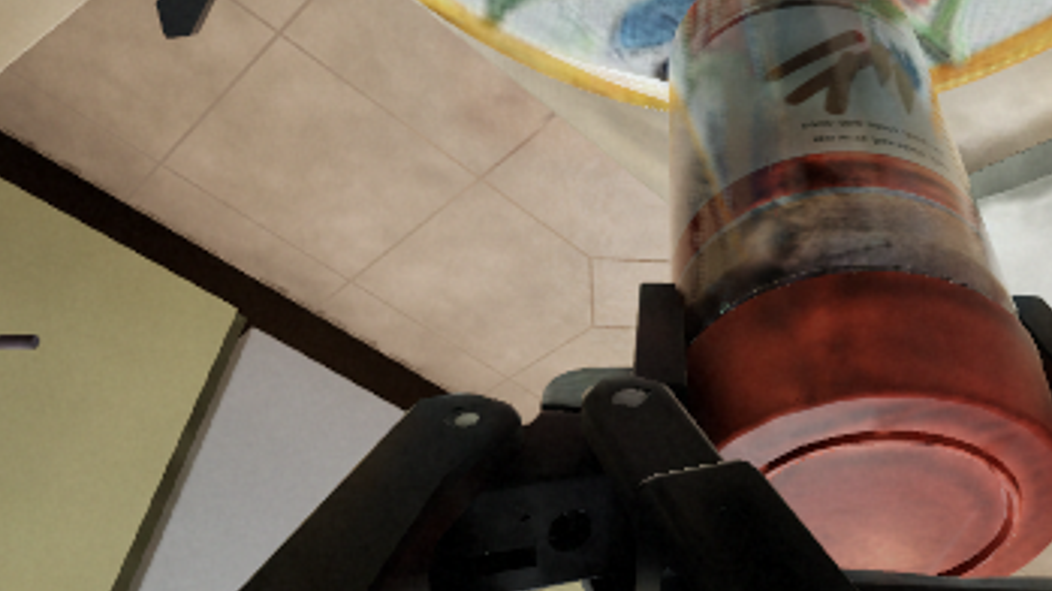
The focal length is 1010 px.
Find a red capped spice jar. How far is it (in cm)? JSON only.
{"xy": [824, 85], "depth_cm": 16.8}
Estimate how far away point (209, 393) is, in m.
1.603
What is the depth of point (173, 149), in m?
1.589
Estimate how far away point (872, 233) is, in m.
0.140
